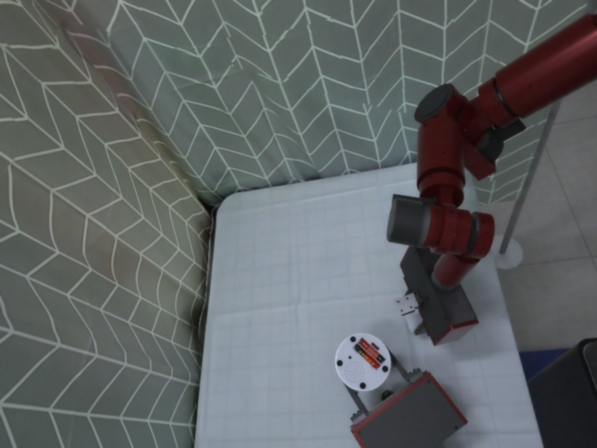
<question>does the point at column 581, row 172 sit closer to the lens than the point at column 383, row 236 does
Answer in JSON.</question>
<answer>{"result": false}</answer>
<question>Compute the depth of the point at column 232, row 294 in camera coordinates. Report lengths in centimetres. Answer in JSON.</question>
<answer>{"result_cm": 90.8}</answer>
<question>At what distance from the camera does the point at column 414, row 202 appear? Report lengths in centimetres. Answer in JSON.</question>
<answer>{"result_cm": 50.6}</answer>
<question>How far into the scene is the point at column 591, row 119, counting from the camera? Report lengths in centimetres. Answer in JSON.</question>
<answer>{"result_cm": 168.0}</answer>
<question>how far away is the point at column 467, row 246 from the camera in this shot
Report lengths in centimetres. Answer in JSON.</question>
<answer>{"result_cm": 49.7}</answer>
